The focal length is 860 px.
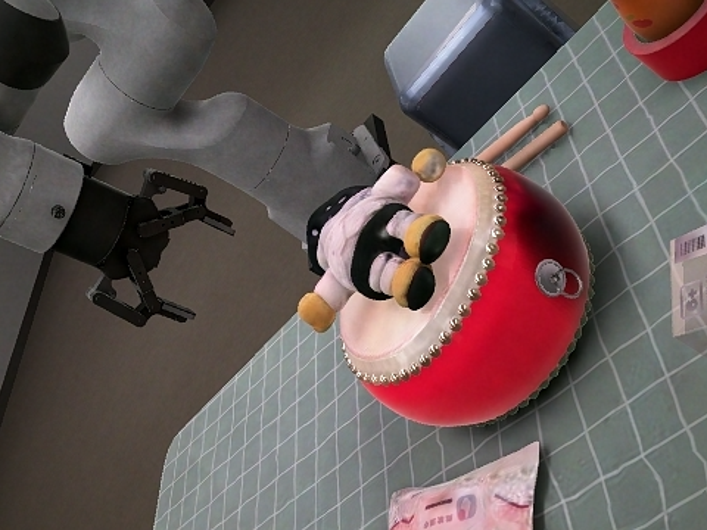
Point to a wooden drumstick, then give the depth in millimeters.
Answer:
[551, 133], 892 millimeters

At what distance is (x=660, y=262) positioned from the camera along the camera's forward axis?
0.700m

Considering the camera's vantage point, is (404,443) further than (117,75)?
No

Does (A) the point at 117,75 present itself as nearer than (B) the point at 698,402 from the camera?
No

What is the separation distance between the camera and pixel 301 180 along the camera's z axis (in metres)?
1.125

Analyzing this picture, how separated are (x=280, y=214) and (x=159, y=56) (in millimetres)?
275

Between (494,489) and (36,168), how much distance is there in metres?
0.461

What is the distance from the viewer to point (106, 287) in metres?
0.803

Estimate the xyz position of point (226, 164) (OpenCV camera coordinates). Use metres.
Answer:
(-0.163, -0.129, 1.098)

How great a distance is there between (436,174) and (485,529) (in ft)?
0.969

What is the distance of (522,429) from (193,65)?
0.583 m

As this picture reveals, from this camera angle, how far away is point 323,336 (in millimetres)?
1119

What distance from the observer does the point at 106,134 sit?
1.059 m

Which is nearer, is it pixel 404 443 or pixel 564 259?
pixel 564 259

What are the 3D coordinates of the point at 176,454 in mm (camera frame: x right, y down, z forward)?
(-275, 293, 1330)

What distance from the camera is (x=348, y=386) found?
1.008 meters

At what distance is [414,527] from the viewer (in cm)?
75.7

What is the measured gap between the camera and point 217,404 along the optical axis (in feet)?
4.243
